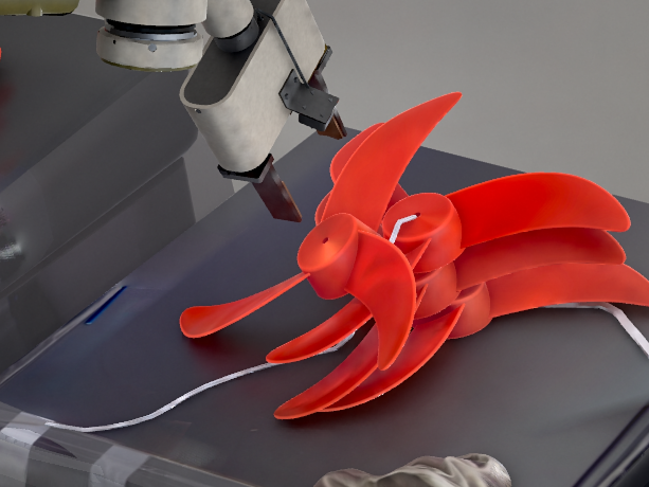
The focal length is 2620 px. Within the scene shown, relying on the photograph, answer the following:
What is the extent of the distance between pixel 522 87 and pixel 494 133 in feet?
0.35

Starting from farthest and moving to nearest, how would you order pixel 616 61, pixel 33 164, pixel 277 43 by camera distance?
pixel 616 61 → pixel 33 164 → pixel 277 43

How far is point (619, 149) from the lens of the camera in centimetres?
360.9

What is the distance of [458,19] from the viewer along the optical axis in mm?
3675

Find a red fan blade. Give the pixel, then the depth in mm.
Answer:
[372, 183], 2345 mm

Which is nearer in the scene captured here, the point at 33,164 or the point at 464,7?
the point at 33,164

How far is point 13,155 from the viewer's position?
2464mm

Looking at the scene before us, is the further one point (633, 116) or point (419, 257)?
point (633, 116)

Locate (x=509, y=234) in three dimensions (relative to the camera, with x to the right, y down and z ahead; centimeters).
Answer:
(16.2, -0.8, 229.2)

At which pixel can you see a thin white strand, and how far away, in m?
[166, 407], 2.296 m

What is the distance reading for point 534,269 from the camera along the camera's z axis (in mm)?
2357

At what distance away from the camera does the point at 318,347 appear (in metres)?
2.23

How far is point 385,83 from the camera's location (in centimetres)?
383.1

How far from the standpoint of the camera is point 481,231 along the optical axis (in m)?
2.30

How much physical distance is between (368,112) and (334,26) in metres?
0.14

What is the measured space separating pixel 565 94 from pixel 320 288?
1.39 metres

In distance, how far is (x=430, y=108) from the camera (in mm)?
2371

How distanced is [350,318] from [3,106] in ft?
1.60

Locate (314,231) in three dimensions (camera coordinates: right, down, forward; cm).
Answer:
(-0.8, -1.1, 232.2)
